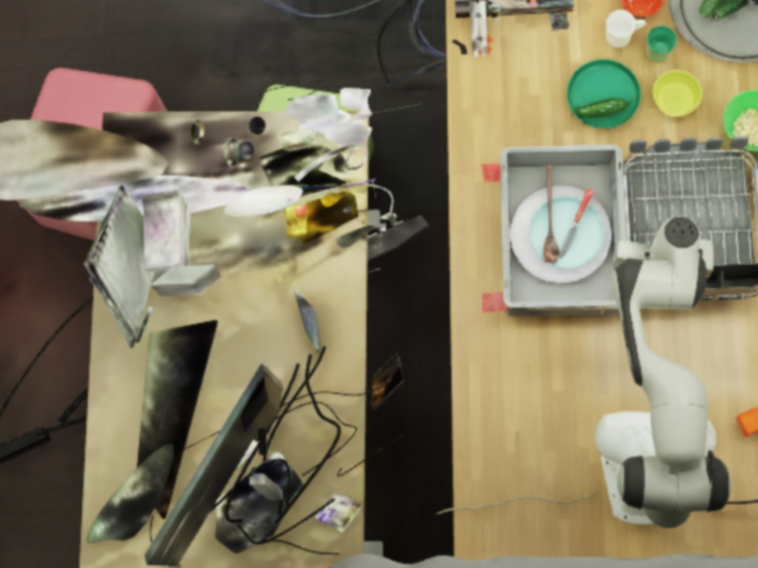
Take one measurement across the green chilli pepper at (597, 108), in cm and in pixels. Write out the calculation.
True span ≈ 13.5 cm
Edges: (578, 113), (631, 102)
Span in pixels = √((631 − 578)² + (113 − 102)²) = 54 px
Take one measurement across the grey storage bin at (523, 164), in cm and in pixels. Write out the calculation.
True span ≈ 40.7 cm
Edges: (562, 146), (565, 314)
Span in pixels = √((565 − 562)² + (314 − 146)²) = 168 px
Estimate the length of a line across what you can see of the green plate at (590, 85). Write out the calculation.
True span ≈ 18.4 cm
Edges: (578, 119), (629, 68)
Span in pixels = √((629 − 578)² + (119 − 68)²) = 72 px
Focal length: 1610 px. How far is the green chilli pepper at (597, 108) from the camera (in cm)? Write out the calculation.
Distance from the camera = focal length × true span / span in pixels = 1610 × 13.5 / 54 = 402.5 cm
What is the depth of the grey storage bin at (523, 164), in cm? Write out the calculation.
Distance from the camera = focal length × true span / span in pixels = 1610 × 40.7 / 168 = 390.0 cm
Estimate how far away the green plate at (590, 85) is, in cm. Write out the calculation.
Distance from the camera = focal length × true span / span in pixels = 1610 × 18.4 / 72 = 411.4 cm
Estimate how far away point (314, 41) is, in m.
4.946
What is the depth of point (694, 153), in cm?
396.1
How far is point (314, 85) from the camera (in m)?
4.907
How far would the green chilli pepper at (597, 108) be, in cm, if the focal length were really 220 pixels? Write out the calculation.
Distance from the camera = focal length × true span / span in pixels = 220 × 13.5 / 54 = 55.0 cm
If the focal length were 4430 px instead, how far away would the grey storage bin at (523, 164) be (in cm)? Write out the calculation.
Distance from the camera = focal length × true span / span in pixels = 4430 × 40.7 / 168 = 1073.2 cm
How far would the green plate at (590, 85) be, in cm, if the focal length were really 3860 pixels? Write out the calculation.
Distance from the camera = focal length × true span / span in pixels = 3860 × 18.4 / 72 = 986.4 cm
